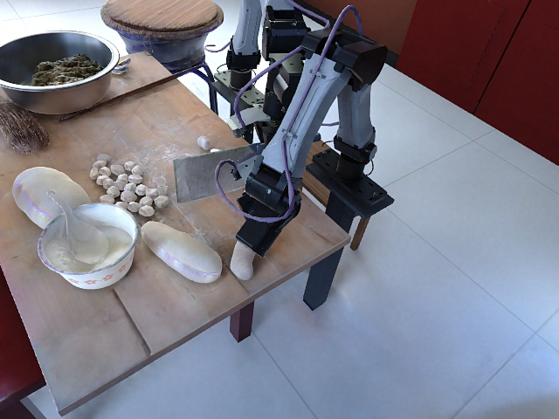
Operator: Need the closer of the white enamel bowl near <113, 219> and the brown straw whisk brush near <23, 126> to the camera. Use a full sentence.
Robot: Between the white enamel bowl near <113, 219> and the brown straw whisk brush near <23, 126>, the one closer to the camera is the white enamel bowl.
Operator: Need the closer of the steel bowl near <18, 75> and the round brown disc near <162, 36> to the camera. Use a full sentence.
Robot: Between the steel bowl near <18, 75> and the round brown disc near <162, 36>, the one closer to the camera is the steel bowl.
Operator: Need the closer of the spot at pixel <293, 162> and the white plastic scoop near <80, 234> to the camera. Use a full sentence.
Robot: Between the spot at pixel <293, 162> and the white plastic scoop near <80, 234>, the one closer to the camera is the spot at pixel <293, 162>.
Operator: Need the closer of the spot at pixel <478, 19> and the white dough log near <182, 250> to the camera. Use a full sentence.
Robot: Between the spot at pixel <478, 19> and the white dough log near <182, 250>, the one closer to the camera is the white dough log near <182, 250>.
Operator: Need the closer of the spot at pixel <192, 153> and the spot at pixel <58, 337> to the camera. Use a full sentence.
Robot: Between the spot at pixel <192, 153> and the spot at pixel <58, 337>, the one closer to the camera is the spot at pixel <58, 337>.
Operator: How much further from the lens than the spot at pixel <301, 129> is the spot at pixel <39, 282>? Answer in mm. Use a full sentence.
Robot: In this image, the spot at pixel <39, 282> is behind the spot at pixel <301, 129> by roughly 143 mm.
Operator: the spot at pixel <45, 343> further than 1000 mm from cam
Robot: no
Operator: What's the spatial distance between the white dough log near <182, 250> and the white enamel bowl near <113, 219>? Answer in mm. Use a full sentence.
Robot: The distance from the white dough log near <182, 250> to the white enamel bowl near <113, 219> is 154 mm.
